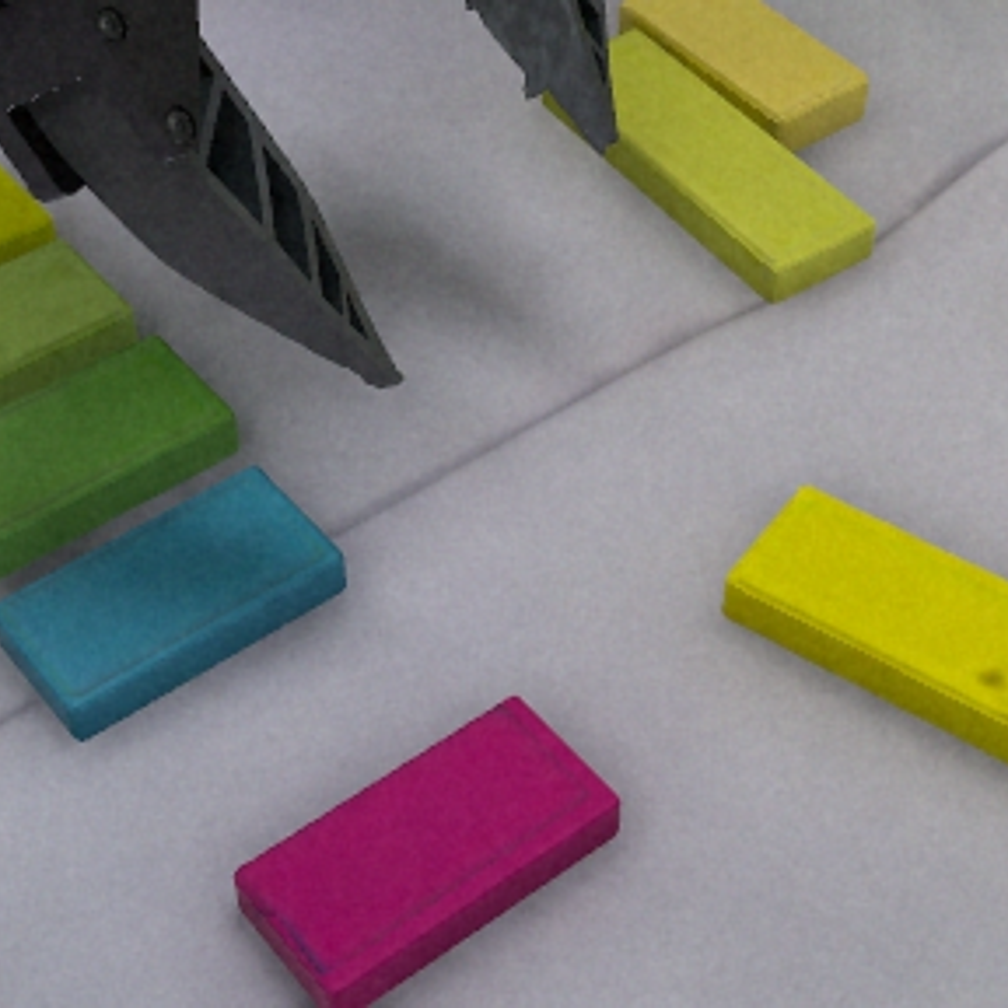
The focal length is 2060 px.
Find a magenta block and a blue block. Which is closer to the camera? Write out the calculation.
Magenta block: pixel (453, 841), depth ≈ 34.6 cm
Blue block: pixel (218, 589), depth ≈ 38.4 cm
Compare the depths: 34.6 < 38.4
Closer to the camera: magenta block
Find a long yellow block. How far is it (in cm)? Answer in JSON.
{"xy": [946, 649], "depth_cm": 37.2}
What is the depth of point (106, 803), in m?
0.366
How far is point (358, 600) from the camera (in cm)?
39.7
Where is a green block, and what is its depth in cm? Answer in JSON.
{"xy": [110, 425], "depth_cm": 41.3}
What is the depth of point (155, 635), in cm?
37.7
